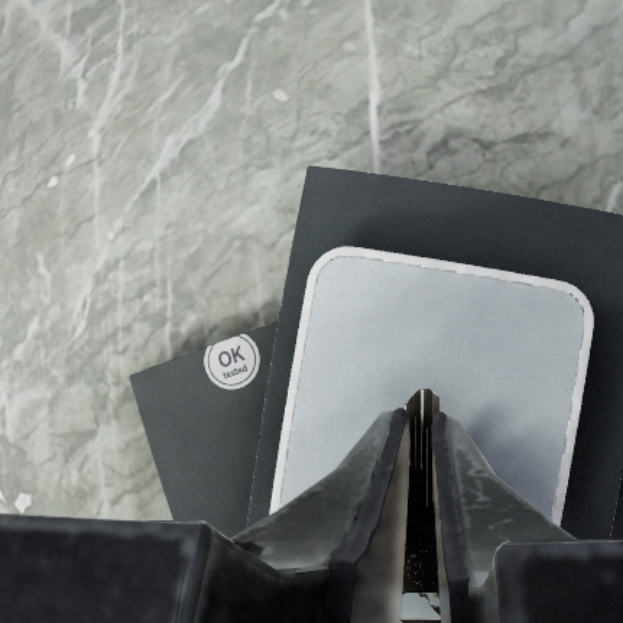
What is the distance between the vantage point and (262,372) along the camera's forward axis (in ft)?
0.76

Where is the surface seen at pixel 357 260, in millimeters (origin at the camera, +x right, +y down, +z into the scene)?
(11, -12, 181)

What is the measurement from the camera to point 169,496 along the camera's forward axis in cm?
23.3

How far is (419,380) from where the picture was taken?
175mm

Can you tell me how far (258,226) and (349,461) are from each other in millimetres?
162

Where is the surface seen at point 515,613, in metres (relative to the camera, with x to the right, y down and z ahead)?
(0.009, 0.014, 0.033)

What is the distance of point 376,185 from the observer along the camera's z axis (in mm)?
206

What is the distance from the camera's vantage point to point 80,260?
0.909 feet

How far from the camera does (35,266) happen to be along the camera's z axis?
11.04 inches

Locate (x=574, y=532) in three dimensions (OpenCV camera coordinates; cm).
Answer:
(6.9, 5.8, 18.5)

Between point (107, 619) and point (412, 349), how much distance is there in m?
0.14

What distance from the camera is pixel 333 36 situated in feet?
0.88

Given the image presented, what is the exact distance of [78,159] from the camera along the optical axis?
282mm

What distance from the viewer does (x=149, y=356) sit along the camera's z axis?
0.876 ft
